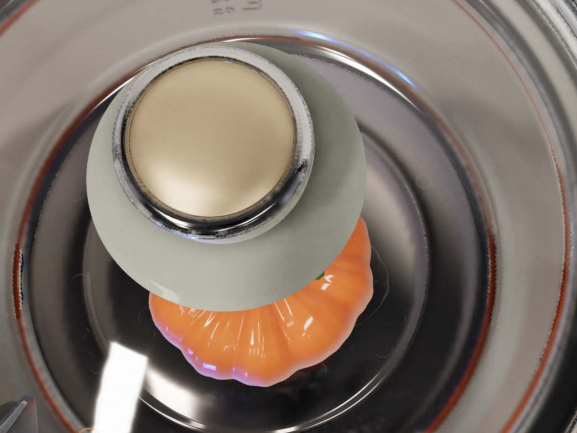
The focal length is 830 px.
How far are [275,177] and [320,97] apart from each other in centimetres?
4.2

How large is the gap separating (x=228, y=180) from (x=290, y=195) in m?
0.01

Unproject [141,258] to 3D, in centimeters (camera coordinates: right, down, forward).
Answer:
(-3.6, 1.0, 20.6)

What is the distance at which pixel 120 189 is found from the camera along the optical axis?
209mm

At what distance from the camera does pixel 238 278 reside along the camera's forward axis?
204 millimetres

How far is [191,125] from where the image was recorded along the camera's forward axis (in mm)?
181

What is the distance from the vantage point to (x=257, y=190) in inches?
7.07

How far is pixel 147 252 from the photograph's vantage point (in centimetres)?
20.6

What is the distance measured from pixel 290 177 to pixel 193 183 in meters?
0.02

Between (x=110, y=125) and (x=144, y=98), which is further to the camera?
(x=110, y=125)

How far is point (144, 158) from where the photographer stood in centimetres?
18.2

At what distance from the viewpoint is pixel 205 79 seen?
7.28 inches

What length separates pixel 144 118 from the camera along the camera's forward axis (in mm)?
184

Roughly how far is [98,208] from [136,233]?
0.039 feet

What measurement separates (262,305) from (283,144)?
0.04 m

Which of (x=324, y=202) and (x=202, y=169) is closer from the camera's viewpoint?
(x=202, y=169)

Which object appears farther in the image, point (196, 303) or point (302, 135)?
point (196, 303)

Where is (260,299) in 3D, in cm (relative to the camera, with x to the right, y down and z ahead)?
(-0.7, 2.0, 20.3)

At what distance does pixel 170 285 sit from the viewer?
20.4cm

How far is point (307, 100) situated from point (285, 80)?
0.03 metres

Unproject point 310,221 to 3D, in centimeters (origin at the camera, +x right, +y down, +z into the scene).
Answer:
(0.5, 0.1, 20.6)
